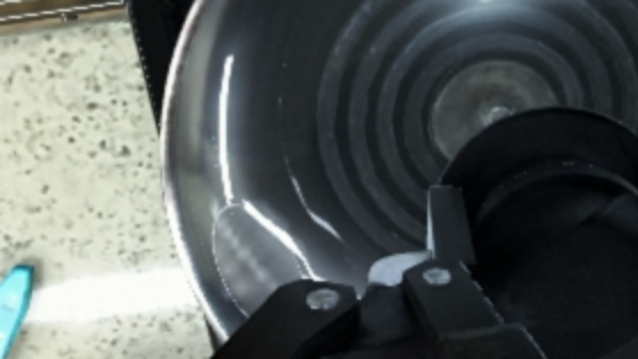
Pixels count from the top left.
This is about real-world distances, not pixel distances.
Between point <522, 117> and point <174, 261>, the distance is twenty-nine centimetres.
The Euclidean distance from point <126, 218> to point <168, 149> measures twenty-two centimetres.
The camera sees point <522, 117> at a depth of sixteen centimetres.
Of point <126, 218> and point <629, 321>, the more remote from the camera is point <126, 218>.
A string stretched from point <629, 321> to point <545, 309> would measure two centimetres.
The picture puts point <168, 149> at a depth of twenty centimetres.
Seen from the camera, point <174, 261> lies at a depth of forty-two centimetres.
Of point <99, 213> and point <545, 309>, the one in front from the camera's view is point <545, 309>.
